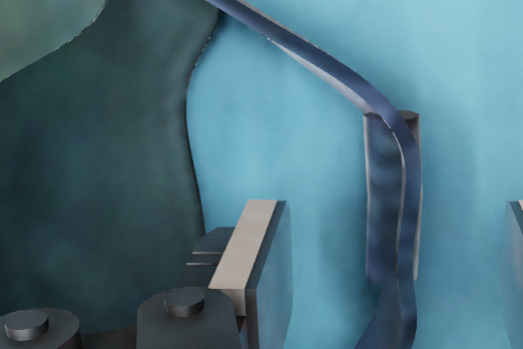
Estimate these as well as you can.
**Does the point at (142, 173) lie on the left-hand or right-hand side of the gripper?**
Left.

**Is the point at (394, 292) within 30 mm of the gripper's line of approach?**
Yes.

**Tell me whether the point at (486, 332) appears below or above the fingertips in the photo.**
Below.

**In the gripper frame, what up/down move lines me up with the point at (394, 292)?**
Down 13 mm.

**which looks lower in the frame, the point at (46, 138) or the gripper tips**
The gripper tips.

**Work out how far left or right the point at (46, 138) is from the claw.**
Left 64 mm.

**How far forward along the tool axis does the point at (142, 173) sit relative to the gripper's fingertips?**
19 mm.

